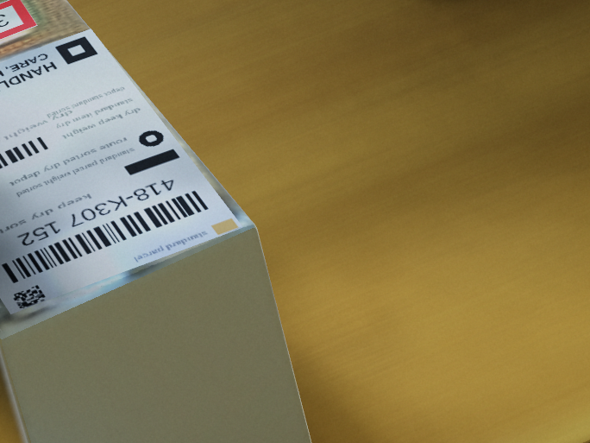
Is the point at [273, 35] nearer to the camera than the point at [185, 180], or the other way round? Of the point at [185, 180] and the point at [273, 35], nearest the camera position is the point at [185, 180].
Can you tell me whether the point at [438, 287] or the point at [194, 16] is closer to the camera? Between the point at [438, 287] and the point at [194, 16], the one closer to the camera is the point at [438, 287].
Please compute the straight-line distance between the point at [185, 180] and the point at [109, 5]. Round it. Measured in 3D, the distance from the point at [185, 180] to the point at [109, 5] is 35 cm.
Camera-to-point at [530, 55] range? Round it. The distance between the lens and the point at [530, 55] is 83 cm.
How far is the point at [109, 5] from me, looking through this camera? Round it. The depth of the point at [109, 5] is 92 cm.
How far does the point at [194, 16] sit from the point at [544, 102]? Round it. Measured in 3D, the distance from the point at [544, 102] to the point at [194, 16] is 17 cm.
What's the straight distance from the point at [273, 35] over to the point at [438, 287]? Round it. The Euclidean distance from the point at [273, 35] to the point at [438, 287] measures 19 cm.
